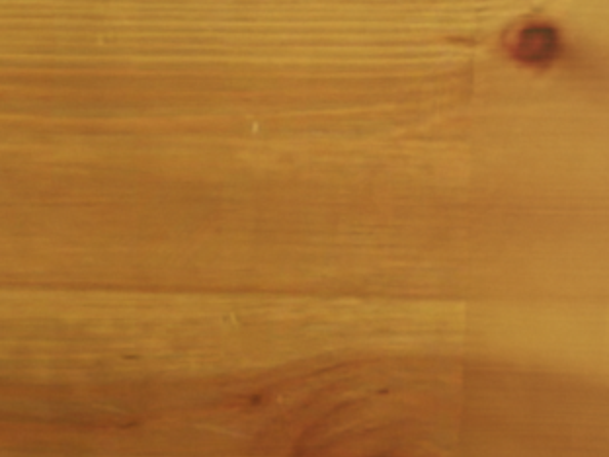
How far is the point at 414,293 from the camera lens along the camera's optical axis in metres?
0.259

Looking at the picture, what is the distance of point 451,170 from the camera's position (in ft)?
0.847

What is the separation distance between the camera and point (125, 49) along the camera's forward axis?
25.7 centimetres

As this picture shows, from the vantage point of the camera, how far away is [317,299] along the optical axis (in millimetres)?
259

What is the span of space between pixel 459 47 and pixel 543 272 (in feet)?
0.226

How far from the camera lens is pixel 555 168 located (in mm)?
258

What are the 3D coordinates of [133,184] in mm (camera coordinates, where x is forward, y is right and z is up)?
(258, -51, 13)

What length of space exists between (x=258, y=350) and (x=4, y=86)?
0.109 meters

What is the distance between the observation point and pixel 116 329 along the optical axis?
259 millimetres

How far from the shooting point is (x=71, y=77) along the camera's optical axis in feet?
0.843

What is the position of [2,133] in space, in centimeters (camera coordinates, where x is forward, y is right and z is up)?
(25.8, -9.1, 2.8)

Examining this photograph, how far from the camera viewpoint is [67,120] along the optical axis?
0.257m

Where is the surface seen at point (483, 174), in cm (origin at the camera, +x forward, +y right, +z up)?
(25.8, 5.1, 1.6)

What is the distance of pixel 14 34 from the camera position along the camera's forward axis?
10.10 inches
